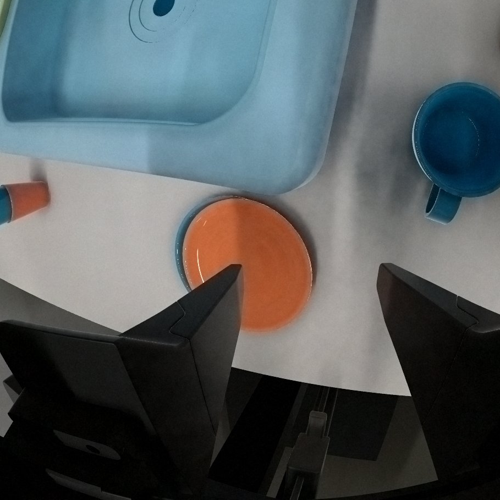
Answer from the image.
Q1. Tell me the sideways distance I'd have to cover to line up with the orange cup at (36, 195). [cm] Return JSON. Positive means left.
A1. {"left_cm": 27.2}

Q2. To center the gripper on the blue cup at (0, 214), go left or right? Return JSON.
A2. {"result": "left"}

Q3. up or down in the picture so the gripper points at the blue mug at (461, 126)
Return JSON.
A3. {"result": "up"}

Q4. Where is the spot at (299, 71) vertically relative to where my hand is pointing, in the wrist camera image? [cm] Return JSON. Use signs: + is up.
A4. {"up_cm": 7.0}

